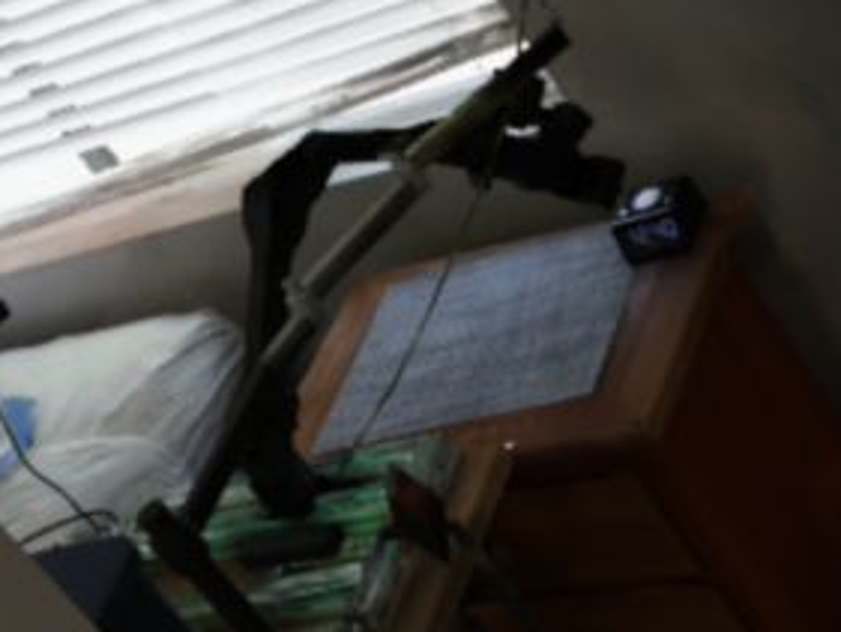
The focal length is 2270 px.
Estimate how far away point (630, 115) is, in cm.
298.2
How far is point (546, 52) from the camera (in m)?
2.450
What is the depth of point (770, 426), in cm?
290.5
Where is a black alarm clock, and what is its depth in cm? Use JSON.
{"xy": [644, 220], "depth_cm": 284.2}
